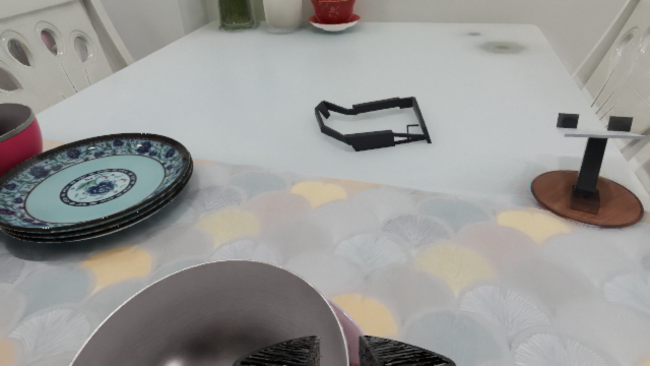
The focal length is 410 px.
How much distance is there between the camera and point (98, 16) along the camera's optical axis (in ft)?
2.850

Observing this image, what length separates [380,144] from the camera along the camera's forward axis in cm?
48.3

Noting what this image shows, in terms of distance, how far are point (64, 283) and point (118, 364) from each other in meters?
0.161

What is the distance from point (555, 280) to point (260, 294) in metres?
0.224

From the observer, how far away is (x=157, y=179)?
0.418 meters

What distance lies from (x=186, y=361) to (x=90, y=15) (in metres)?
0.891

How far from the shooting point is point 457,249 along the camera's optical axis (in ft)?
1.120

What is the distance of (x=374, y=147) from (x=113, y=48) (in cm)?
71.2

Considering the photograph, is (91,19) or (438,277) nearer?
(438,277)

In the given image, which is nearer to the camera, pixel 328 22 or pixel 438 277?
pixel 438 277

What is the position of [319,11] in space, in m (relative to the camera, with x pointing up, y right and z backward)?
(0.375, -0.012, -0.906)

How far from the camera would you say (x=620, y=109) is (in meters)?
0.651

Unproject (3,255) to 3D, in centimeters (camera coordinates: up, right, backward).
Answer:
(-6.2, -27.7, -35.6)

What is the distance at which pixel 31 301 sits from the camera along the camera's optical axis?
0.312 metres

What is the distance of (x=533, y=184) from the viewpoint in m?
0.408

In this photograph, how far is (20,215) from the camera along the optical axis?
36.8cm

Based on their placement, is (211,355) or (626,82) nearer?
(211,355)
